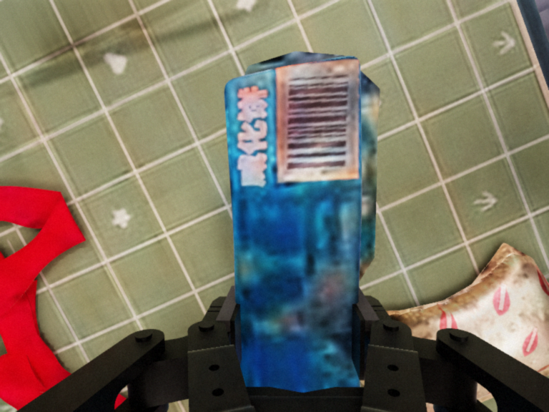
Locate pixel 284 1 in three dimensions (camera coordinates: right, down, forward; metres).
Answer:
(0.007, -0.142, 0.238)

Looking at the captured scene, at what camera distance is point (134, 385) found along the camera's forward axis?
10.1 centimetres

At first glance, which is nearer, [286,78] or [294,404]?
[294,404]

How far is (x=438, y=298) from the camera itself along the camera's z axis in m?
0.26

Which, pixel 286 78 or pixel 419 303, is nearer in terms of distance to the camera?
pixel 286 78

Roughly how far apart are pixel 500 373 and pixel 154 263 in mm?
228

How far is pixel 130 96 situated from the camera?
24.6 cm

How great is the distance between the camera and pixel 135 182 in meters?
0.25

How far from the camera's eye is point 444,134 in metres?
0.25

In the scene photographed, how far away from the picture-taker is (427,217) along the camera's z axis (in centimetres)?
25.3

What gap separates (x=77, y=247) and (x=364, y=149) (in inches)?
8.89

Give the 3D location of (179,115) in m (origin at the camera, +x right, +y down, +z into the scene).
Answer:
(-0.068, -0.065, 0.247)

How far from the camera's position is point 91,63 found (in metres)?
0.24

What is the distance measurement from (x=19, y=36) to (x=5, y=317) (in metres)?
0.20

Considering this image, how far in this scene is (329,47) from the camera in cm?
24.1

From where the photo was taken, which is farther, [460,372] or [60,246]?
[60,246]

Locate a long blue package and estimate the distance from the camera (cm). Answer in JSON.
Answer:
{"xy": [271, 136], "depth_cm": 12.2}

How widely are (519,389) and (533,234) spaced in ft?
0.73
